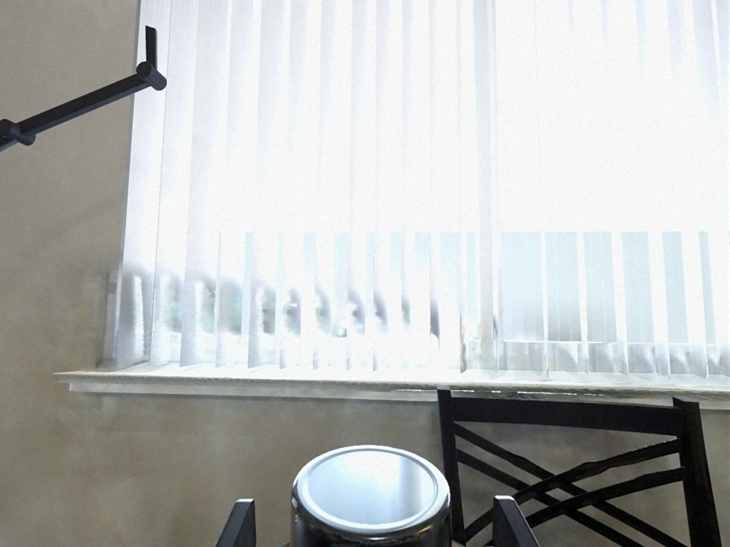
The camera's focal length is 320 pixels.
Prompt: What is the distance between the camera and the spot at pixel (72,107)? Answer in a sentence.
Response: That's 0.592 m.

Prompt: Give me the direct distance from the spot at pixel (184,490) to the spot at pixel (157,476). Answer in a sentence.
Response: It's about 0.073 m.

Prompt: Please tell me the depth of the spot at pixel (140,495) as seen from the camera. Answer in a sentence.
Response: It's 0.738 m away.

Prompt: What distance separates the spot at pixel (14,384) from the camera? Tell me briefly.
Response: Around 0.773 m.

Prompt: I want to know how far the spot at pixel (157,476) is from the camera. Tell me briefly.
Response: Looks like 0.739 m.

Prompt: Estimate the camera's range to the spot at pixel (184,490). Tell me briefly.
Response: About 0.732 m.

